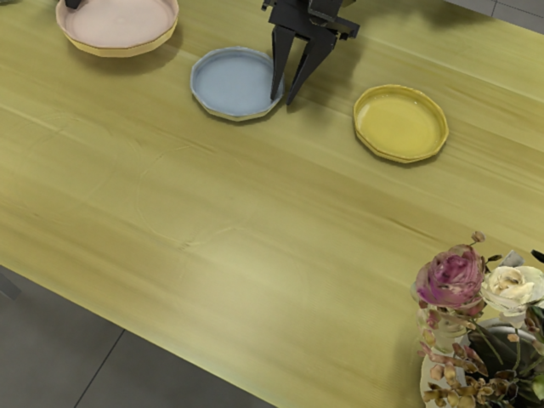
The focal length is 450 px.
Operator: Which is nearer in depth, the yellow saucer located at 413,130 or the spot at 321,347?
(1) the yellow saucer located at 413,130
(2) the spot at 321,347
Robot: 2
Operator: Tell me if the blue saucer located at 224,85 is farther away than the spot at 297,389.
(1) No
(2) Yes
Robot: 2
Operator: Does the spot at 141,205 sit beyond the 93 centimetres mark from the camera?
(1) No
(2) Yes
Robot: 1
Operator: Report the depth value at the spot at 41,244.
(1) 41.5 centimetres
(2) 83.9 centimetres
Robot: 1
